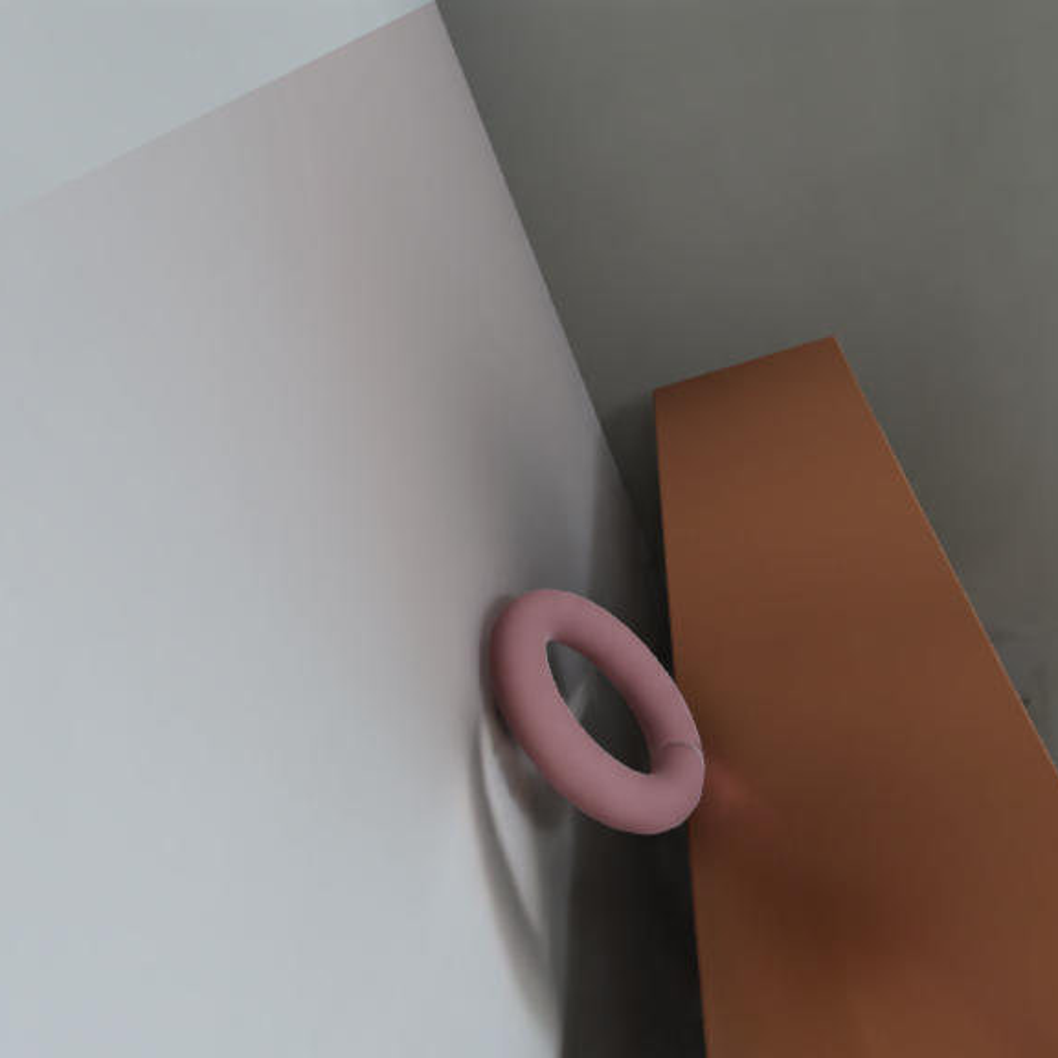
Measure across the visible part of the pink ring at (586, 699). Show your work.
Physical size ≈ 5.8 cm
Opposite edges: (512, 600), (679, 824)
Apparent size = √((679 − 512)² + (824 − 600)²) = 279 px
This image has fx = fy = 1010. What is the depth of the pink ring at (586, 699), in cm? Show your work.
Distance = focal length × physical size / apparent size = 1010 × 5.8 / 279 = 21.0 cm
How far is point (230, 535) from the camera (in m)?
0.130
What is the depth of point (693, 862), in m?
0.213
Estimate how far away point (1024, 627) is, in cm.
50.7
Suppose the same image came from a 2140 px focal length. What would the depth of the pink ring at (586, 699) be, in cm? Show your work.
Distance = focal length × physical size / apparent size = 2140 × 5.8 / 279 = 44.5 cm
